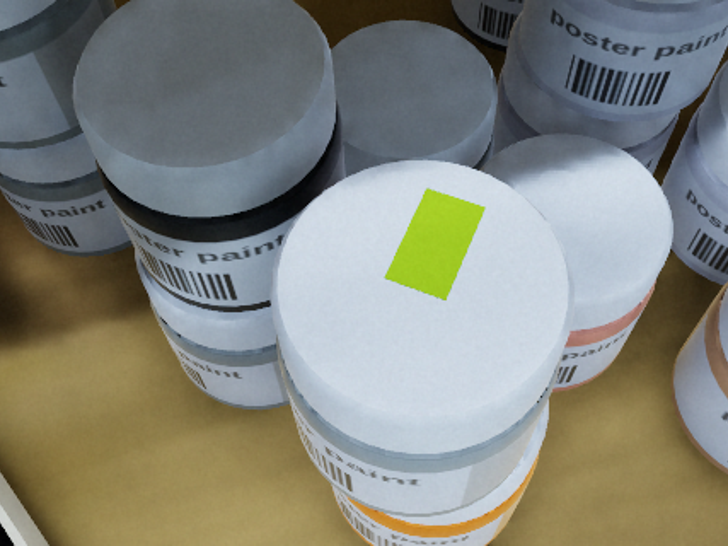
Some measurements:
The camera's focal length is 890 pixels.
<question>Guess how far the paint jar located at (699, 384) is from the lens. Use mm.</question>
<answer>about 213 mm</answer>
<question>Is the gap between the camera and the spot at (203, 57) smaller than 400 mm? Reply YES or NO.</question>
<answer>YES</answer>
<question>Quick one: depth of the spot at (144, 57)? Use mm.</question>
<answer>about 158 mm</answer>
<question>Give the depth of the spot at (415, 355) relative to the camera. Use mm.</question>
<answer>about 129 mm</answer>
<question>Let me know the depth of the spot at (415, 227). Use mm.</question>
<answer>about 139 mm</answer>
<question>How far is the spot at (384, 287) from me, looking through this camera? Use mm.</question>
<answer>about 135 mm</answer>
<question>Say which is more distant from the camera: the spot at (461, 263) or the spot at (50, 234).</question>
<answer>the spot at (50, 234)</answer>
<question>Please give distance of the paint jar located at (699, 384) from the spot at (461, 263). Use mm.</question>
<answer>about 104 mm</answer>
